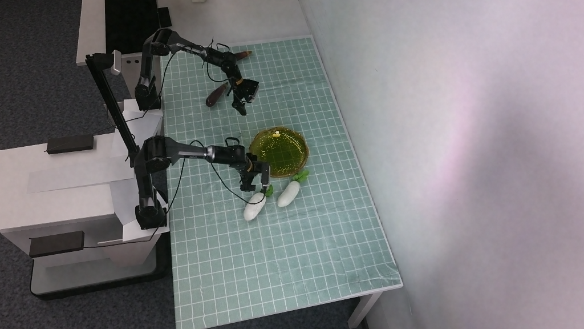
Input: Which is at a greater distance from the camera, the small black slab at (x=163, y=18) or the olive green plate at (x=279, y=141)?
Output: The small black slab.
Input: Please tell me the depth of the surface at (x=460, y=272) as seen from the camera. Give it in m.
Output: Around 1.10 m.
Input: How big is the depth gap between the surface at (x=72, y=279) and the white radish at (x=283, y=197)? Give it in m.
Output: Around 0.45 m.
